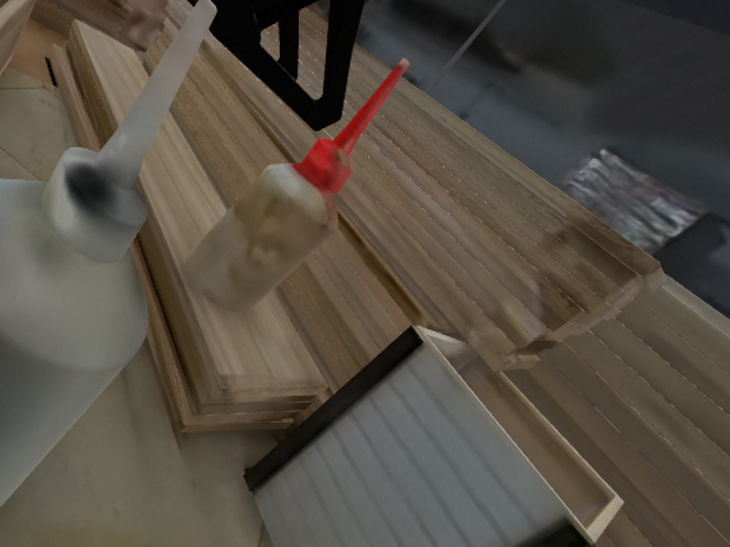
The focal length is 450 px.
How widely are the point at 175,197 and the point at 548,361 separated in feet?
1.076

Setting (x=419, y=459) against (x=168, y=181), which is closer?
(x=419, y=459)

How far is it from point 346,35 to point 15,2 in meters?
0.320

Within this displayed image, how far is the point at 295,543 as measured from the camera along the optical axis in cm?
25.7

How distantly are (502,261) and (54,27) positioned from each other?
71.0 cm

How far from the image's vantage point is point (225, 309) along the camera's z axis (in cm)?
28.3

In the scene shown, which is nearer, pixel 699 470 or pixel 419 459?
pixel 419 459

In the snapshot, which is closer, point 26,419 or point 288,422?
point 26,419

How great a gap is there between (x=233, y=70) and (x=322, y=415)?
0.370m

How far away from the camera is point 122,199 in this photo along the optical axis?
116mm

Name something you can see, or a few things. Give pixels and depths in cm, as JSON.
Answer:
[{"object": "white slatted box", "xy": [423, 511], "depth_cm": 23.2}, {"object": "red nozzle glue bottle", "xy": [276, 235], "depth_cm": 25.8}]

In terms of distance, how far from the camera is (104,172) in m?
0.112

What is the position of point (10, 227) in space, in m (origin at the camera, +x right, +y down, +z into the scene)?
(-0.098, -0.012, 0.103)

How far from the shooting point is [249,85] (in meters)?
0.434

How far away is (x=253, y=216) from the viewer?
257 mm

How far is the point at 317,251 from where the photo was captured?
0.361 m

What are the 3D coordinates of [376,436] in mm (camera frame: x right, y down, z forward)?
(0, 84, 250)

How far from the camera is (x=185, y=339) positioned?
0.837ft
